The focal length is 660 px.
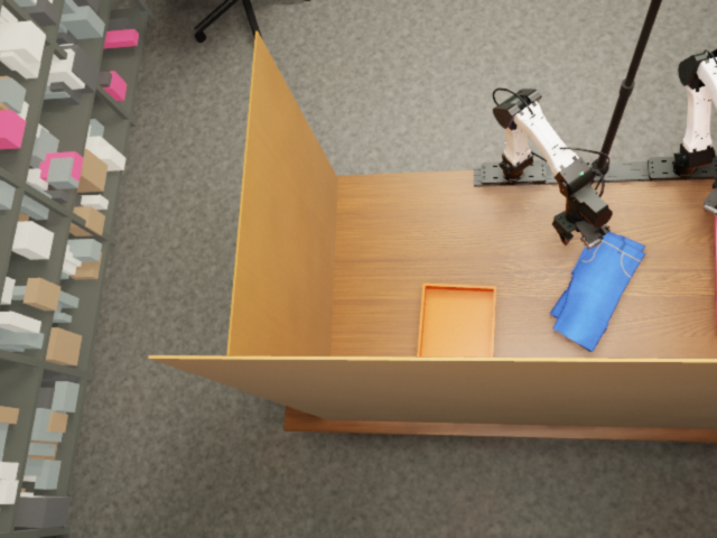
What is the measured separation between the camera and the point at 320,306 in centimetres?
195.7

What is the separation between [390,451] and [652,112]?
1.836 metres

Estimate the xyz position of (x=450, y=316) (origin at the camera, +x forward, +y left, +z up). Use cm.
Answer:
(200.4, -28.1, -14.5)

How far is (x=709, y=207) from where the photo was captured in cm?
165.8

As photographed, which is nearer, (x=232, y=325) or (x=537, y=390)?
(x=537, y=390)

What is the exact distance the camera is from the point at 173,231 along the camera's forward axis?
3.167 metres

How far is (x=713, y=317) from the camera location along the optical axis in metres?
1.852

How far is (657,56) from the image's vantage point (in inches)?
115.35

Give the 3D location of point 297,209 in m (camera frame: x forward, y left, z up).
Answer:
(1.757, 0.161, 0.159)

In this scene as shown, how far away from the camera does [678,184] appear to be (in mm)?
1986

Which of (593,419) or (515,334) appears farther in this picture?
(515,334)

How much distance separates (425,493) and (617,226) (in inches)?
50.40

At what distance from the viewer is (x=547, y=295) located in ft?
6.455

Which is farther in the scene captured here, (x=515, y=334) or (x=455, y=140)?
(x=455, y=140)

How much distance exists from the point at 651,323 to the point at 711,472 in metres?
0.904

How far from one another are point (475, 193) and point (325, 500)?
138.1 centimetres

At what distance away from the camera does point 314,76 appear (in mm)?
3268
